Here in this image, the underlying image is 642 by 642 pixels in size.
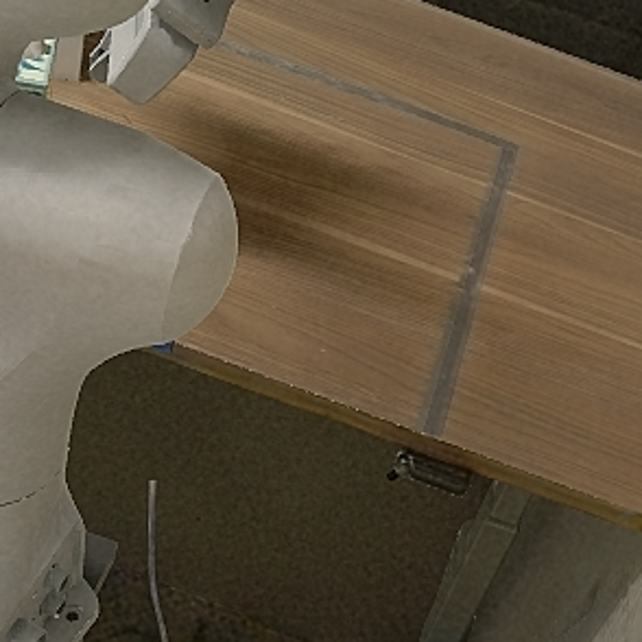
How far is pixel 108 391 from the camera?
2.261 m

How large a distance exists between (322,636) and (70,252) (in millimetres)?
1461

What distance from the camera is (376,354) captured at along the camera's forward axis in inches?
46.56

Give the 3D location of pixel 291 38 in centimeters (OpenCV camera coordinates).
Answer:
(-3.4, -33.0, 154.5)

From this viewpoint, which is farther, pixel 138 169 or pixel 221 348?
pixel 221 348

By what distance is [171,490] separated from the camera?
2138 mm

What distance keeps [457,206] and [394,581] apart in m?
0.904

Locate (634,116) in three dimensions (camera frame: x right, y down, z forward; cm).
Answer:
(38.3, -24.9, 159.8)

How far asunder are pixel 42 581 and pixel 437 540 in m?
1.410

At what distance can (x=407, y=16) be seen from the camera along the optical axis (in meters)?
1.647

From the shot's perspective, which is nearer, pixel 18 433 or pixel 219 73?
pixel 18 433

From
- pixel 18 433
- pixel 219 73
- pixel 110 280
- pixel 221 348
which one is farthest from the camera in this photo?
pixel 219 73

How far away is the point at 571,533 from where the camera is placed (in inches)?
60.75

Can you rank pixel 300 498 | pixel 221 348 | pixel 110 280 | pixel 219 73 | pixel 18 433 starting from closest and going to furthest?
pixel 110 280, pixel 18 433, pixel 221 348, pixel 219 73, pixel 300 498

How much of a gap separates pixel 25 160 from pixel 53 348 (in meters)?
0.099

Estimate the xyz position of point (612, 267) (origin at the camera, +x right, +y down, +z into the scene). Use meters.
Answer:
(0.304, -0.056, 1.362)

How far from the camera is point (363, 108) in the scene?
4.832 feet

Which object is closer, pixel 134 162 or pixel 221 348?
pixel 134 162

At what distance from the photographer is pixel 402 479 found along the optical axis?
2266 millimetres

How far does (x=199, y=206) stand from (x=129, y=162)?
4.0 centimetres

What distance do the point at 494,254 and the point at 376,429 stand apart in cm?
28.4

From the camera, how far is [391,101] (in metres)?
1.496

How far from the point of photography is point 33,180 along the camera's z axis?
0.635 m
